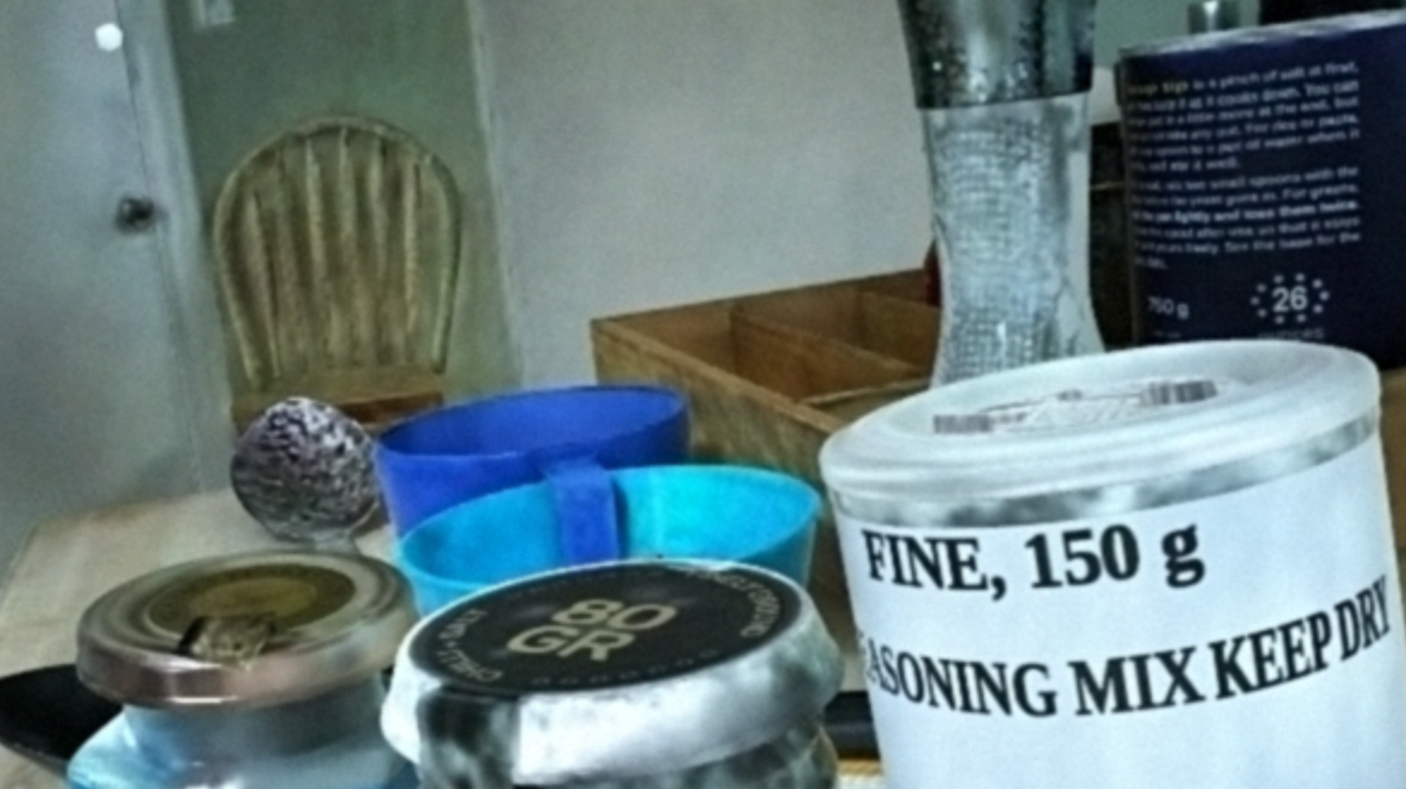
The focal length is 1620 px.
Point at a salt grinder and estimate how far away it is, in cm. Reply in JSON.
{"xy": [1030, 178], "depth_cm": 44.6}
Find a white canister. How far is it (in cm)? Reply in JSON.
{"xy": [1215, 672], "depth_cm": 13.2}
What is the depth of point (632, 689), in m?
0.175
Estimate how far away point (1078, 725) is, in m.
0.135
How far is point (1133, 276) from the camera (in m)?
0.498
